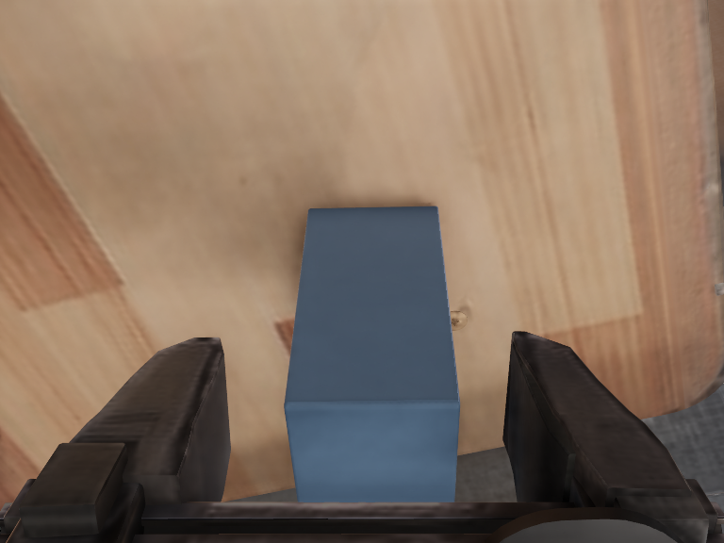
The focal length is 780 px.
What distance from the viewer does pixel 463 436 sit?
229mm

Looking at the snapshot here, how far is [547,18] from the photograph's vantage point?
0.498ft

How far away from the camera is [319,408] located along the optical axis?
0.131 m

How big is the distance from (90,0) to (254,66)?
0.033 metres

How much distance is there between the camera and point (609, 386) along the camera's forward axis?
0.706ft

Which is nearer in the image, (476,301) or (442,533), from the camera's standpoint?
(442,533)

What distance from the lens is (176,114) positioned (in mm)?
166

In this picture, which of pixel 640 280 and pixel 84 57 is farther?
pixel 640 280

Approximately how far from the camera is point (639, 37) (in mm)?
154

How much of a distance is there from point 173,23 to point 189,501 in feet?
0.305

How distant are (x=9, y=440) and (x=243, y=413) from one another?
73 millimetres

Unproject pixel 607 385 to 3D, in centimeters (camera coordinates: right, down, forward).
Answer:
(6.8, 3.1, 21.5)

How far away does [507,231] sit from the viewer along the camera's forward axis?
18.3cm

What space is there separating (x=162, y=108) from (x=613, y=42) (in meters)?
0.093

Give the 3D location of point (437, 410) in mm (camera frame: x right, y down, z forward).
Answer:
(13, 23, 131)

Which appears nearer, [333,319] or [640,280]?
[333,319]

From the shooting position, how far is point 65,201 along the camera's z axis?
0.180m
